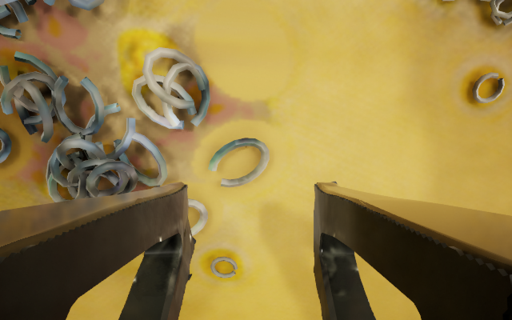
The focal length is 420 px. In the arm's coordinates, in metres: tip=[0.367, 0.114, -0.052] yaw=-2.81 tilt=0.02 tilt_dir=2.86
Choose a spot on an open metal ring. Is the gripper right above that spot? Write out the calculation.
Open metal ring: pixel (227, 150)
Going straight down, the gripper lands at: (250, 156)
Error right in the picture: about -0.007 m
Error up in the picture: about 0.002 m
Picture right, in the arm's axes = (cos(yaw), sin(yaw)) = (cos(-2.81), sin(-2.81)) = (-0.946, -0.326)
Picture up, in the arm's axes = (-sin(yaw), cos(yaw)) = (0.326, -0.946)
Move = error right * picture right + error up * picture up = -0.007 * (-0.946, -0.326) + 0.002 * (0.326, -0.946) = (0.007, 0.000) m
New position = tip + move = (0.367, 0.114) + (0.007, 0.000) = (0.374, 0.114) m
Length of the move = sqrt(0.007^2 + 0.000^2) = 0.007 m
Lined up (within 0.02 m)? 0.007 < 0.02, so yes
